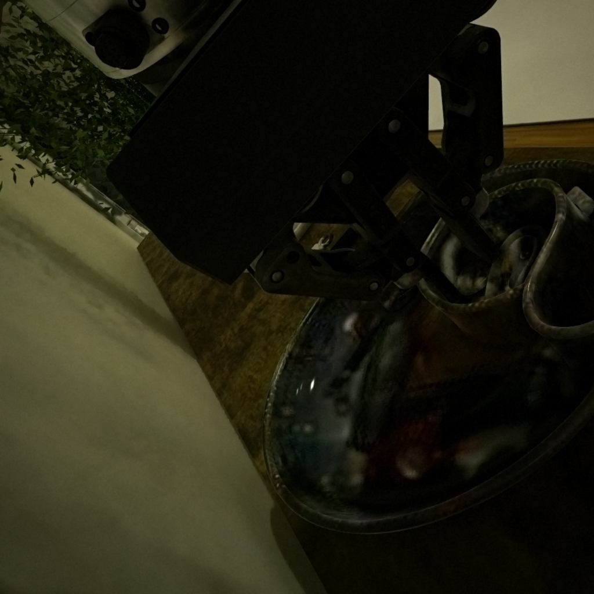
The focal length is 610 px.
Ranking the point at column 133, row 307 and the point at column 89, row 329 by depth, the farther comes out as the point at column 133, row 307.
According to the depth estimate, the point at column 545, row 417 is 30.6 centimeters from the camera.
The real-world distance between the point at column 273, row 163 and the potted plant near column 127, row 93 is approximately 66.4 centimeters.
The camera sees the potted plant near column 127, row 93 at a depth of 71.5 centimeters.
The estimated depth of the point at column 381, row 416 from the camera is 40.8 centimeters.
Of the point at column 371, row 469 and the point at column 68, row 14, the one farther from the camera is the point at column 371, row 469.
